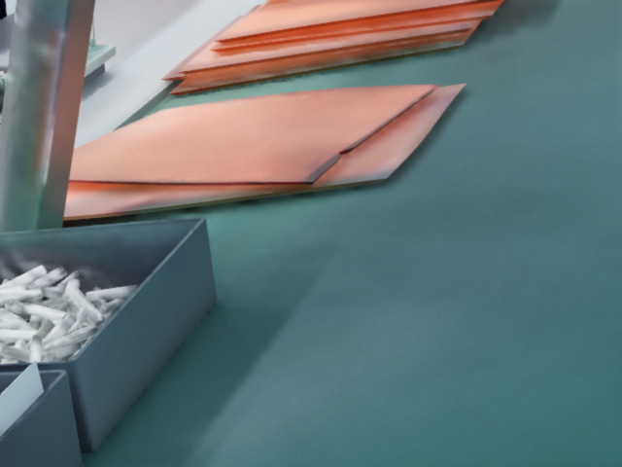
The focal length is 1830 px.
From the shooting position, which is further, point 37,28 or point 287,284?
point 37,28

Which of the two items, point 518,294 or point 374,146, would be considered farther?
point 374,146

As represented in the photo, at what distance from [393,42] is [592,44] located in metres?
0.148

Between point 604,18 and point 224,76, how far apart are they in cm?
27.4

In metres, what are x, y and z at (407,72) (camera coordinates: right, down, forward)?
(0.065, -0.107, 1.219)

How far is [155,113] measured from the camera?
123.7 centimetres

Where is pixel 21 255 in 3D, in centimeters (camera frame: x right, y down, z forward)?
(-14.2, 1.1, 89.9)

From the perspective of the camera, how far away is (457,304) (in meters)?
0.816

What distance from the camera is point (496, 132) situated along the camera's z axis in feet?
3.405

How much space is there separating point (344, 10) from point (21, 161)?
0.405 meters

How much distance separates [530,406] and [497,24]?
2.000ft

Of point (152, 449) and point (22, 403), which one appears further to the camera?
point (152, 449)

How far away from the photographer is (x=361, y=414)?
72.0 centimetres

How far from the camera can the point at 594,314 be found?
80.1cm

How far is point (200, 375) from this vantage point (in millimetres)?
793

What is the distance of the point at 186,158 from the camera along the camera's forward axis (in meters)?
1.094

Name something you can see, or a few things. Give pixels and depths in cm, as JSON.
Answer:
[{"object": "orange-pink sheet", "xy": [311, 119], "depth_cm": 111.9}]

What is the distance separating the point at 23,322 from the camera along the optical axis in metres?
0.852
